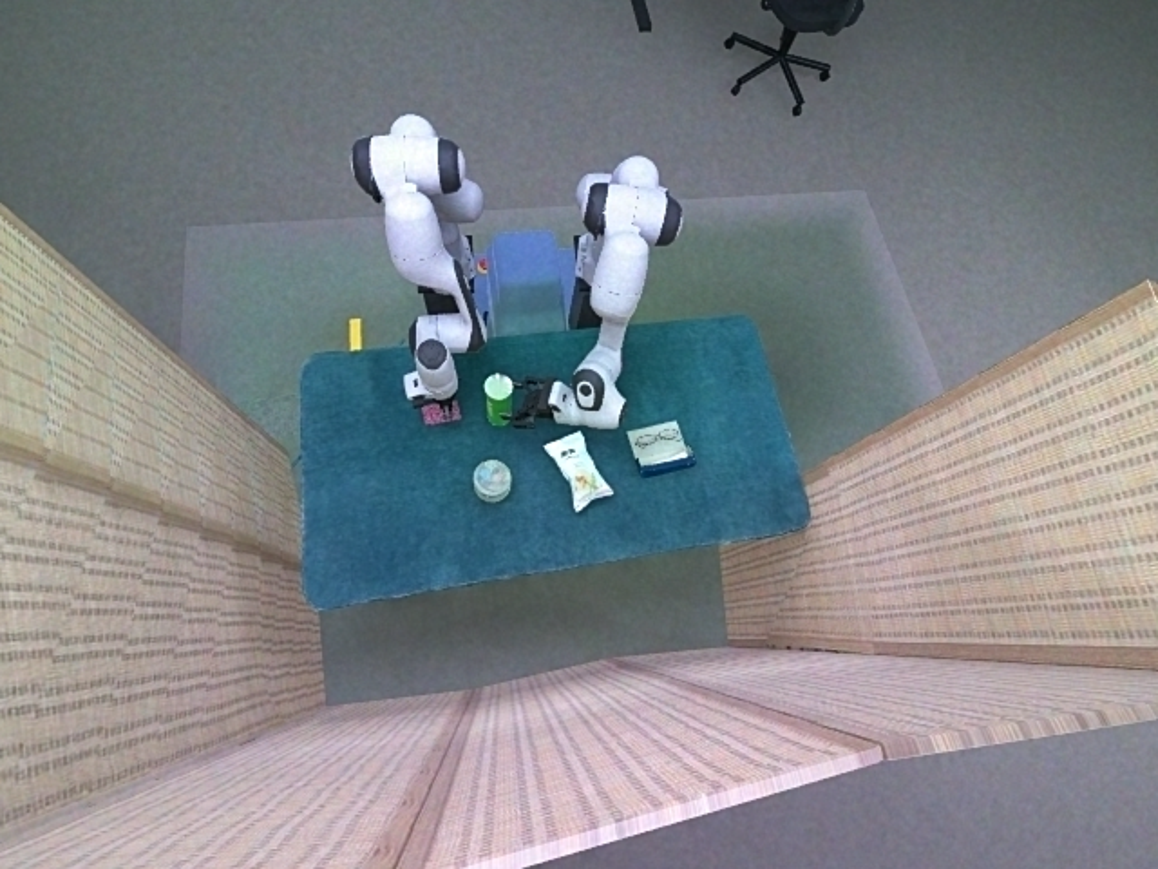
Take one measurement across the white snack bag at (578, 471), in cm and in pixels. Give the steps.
Real span ≈ 19.8 cm
Endpoints: (561, 438), (593, 498)
Apparent span = √((593 - 561)² + (498 - 438)²) = 68 px
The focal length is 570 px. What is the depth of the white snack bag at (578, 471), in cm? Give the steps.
Depth = focal length × real span / apparent span = 570 × 19.8 / 68 = 166.0 cm
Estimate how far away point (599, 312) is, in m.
1.25
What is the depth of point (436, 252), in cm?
117.5
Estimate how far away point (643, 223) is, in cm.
119.4
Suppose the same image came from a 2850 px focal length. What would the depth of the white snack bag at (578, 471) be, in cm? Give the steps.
Depth = focal length × real span / apparent span = 2850 × 19.8 / 68 = 829.9 cm
